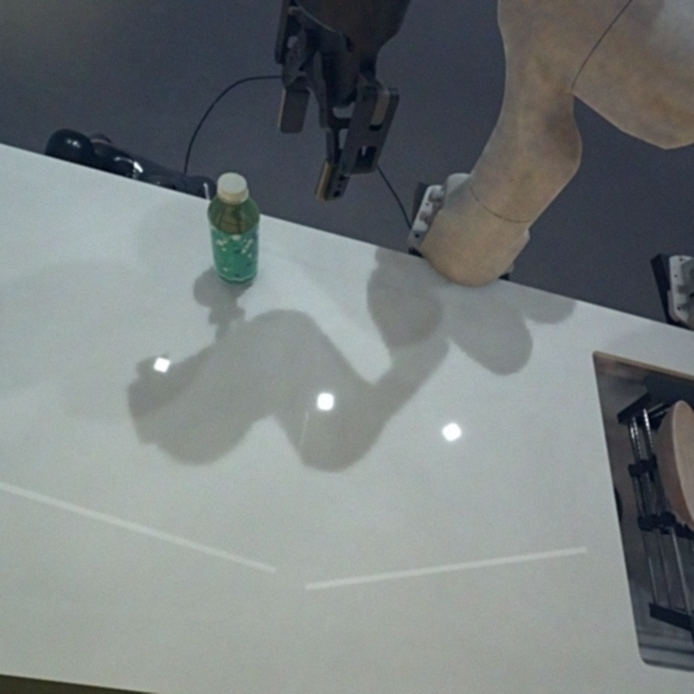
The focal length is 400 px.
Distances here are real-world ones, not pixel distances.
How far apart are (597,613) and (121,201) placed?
799mm

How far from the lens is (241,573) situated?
40.1 centimetres

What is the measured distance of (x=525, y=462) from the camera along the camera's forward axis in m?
0.521

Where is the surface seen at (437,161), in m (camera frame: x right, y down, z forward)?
(0.477, -0.976, 2.102)

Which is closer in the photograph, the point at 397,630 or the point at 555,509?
the point at 397,630

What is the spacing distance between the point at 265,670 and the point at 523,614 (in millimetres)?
279

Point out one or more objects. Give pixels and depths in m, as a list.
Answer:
- green container (233, 238): 0.453 m
- dish rack (670, 522): 0.571 m

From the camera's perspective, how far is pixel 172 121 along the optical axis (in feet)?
5.972

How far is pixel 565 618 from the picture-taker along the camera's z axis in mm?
448

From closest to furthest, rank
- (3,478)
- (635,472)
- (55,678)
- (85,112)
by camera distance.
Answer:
(55,678)
(3,478)
(635,472)
(85,112)

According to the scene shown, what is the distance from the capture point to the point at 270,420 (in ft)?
1.558

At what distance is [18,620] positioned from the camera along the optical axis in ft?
1.152

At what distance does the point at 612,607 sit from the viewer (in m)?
0.464

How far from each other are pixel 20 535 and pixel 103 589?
0.095 m

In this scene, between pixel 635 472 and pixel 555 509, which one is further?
pixel 635 472

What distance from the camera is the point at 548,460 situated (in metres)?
0.530

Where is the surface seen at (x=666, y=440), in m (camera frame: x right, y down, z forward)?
(0.451, 0.132, 0.565)

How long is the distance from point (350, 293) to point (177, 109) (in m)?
1.822
